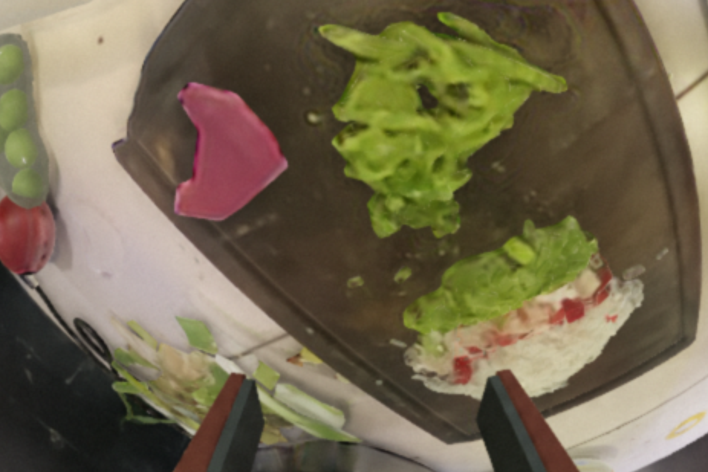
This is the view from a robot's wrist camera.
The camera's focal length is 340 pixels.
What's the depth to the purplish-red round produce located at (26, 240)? Its depth is about 5.8 in.
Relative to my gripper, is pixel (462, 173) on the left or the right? Easy: right.
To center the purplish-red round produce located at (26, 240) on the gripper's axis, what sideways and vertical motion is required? It's 8.5 in to the left and 0.8 in up.
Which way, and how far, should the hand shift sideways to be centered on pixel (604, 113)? Estimate: 3.2 in to the right.
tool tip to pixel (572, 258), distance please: Distance is 3.4 in.
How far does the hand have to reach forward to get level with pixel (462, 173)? 1.2 in in the pointing direction.
